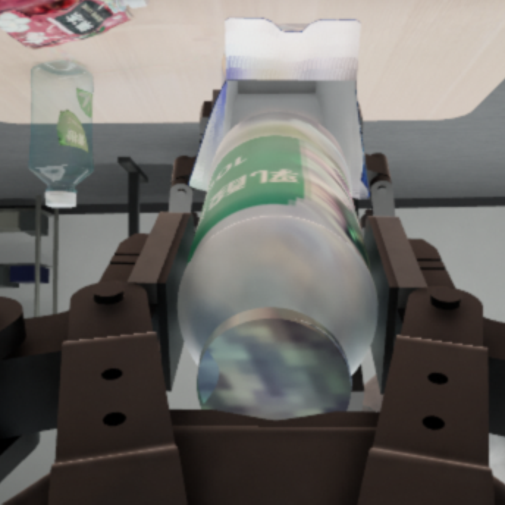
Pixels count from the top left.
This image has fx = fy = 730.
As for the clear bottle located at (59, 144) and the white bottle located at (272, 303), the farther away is the clear bottle.
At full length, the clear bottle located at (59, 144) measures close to 5.6 inches.
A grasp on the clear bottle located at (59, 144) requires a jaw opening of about 2.6 inches.
